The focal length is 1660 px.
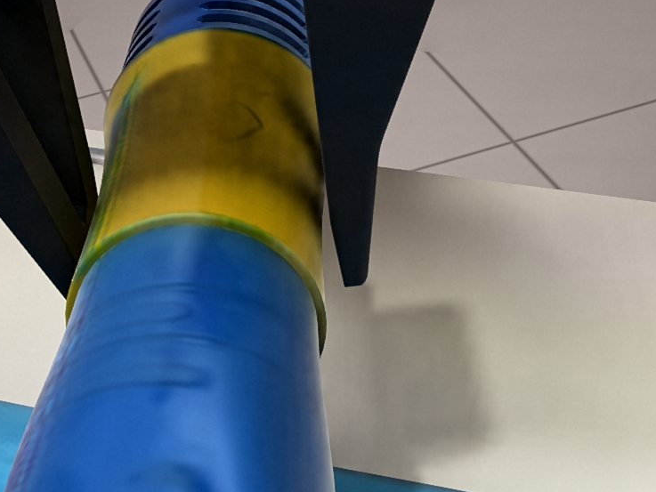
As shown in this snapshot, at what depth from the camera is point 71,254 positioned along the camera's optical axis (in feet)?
0.802

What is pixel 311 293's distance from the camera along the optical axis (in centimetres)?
22.9

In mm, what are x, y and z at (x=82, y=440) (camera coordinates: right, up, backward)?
(-27, -21, -181)

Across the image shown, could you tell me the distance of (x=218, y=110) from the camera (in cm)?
25.0

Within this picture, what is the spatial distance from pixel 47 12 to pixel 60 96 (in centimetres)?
1.3

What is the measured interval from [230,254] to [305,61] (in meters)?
0.067

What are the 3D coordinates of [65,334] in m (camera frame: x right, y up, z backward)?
(-0.034, -0.011, -0.215)

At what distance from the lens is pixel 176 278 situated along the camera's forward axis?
8.26 inches

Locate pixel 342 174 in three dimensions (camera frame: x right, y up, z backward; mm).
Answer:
(2, 10, -233)

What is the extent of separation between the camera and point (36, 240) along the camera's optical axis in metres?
0.241

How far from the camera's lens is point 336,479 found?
11.50 inches

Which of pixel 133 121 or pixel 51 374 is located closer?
pixel 51 374

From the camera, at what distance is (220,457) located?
7.02 inches

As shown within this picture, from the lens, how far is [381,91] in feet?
0.717

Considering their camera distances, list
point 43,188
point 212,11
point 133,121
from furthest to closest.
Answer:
point 212,11 > point 133,121 > point 43,188

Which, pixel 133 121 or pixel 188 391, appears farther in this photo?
pixel 133 121

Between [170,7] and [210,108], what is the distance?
41 mm

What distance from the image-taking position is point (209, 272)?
8.35 inches

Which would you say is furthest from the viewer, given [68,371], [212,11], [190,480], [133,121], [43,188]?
[212,11]

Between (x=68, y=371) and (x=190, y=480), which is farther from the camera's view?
(x=68, y=371)

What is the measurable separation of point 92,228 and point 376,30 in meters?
0.055

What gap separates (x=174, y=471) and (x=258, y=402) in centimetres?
1.9
